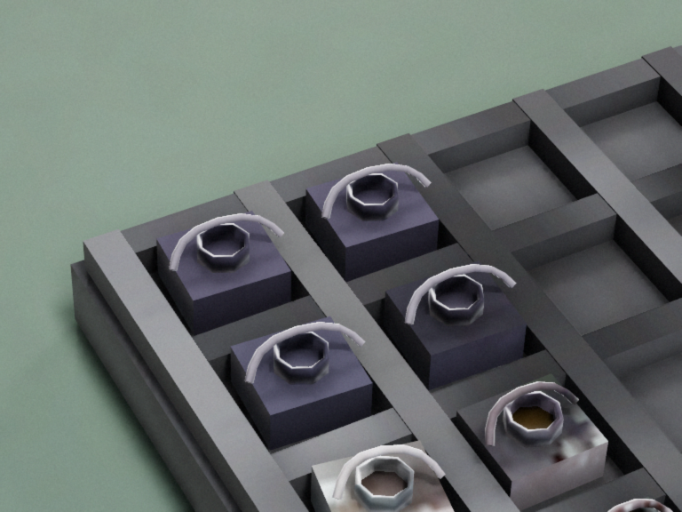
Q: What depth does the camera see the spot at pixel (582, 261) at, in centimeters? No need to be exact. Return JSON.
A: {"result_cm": 61}
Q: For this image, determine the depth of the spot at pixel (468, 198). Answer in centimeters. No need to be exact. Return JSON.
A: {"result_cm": 63}
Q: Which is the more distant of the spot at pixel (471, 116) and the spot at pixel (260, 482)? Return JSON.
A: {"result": "spot at pixel (471, 116)"}
